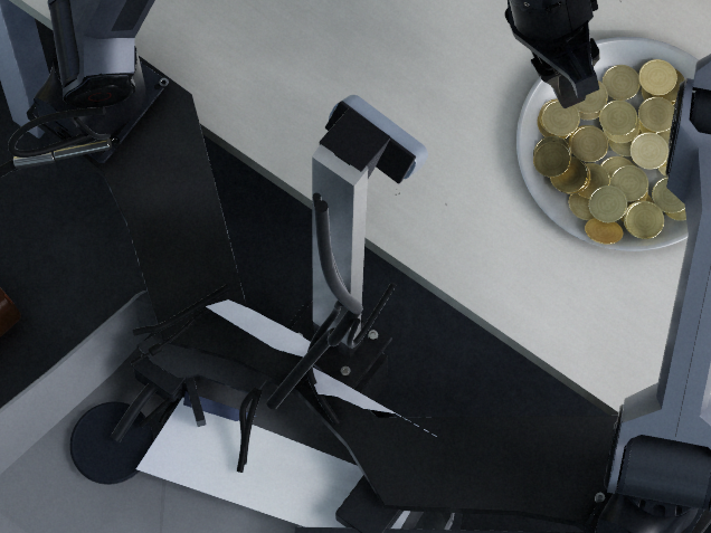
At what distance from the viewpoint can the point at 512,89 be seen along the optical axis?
2758 millimetres

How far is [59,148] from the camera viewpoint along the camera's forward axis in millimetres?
2645

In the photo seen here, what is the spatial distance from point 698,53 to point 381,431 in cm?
45.6

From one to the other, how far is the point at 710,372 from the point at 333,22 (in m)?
0.547

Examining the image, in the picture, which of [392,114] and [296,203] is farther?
[296,203]

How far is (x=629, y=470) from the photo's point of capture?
2.469m

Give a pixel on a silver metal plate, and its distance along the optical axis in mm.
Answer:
(566, 220), 2710 mm

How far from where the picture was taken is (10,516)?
2.668 meters

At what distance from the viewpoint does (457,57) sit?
2.767 meters

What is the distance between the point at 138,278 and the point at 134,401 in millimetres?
821

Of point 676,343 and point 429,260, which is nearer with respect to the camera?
point 676,343

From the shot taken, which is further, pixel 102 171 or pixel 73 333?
pixel 73 333

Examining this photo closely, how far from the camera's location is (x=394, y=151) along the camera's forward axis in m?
2.244

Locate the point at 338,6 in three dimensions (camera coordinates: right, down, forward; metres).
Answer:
(-0.016, -0.235, 2.782)

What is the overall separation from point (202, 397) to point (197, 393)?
0.104 feet

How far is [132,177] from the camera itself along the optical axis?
2711 millimetres

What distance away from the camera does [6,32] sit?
127.27 inches

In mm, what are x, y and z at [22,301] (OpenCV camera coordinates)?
(-375, 39, 3483)
